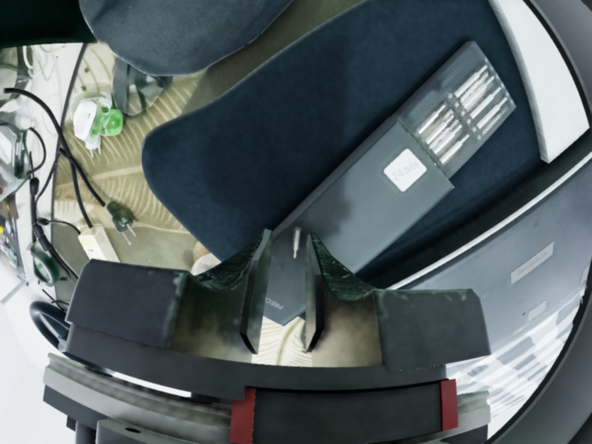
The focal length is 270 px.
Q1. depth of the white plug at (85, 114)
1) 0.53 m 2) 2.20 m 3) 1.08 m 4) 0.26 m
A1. 4) 0.26 m

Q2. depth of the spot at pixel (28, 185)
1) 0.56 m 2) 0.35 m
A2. 2) 0.35 m

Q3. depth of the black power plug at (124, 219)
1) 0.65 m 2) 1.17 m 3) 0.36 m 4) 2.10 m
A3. 3) 0.36 m

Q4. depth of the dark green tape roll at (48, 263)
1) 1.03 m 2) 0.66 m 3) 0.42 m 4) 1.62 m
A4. 3) 0.42 m

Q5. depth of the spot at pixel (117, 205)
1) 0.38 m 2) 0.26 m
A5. 1) 0.38 m

